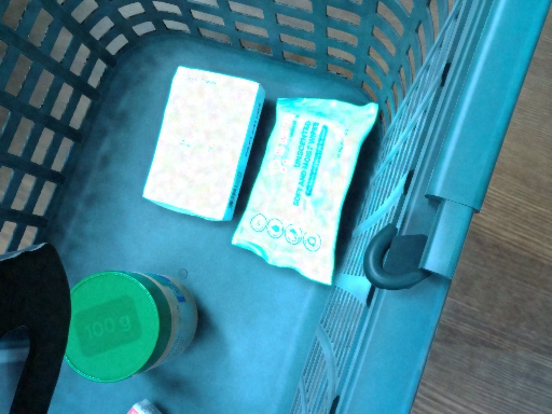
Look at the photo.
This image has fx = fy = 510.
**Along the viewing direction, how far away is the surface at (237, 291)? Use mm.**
Its depth is about 387 mm.

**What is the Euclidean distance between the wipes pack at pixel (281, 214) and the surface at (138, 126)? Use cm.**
That's roughly 14.8 cm.

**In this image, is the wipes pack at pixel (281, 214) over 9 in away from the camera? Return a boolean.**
true

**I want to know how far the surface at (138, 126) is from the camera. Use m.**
Around 0.420 m.

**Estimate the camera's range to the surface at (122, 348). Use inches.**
Roughly 12.1 in.

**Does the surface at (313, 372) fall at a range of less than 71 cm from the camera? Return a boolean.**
true

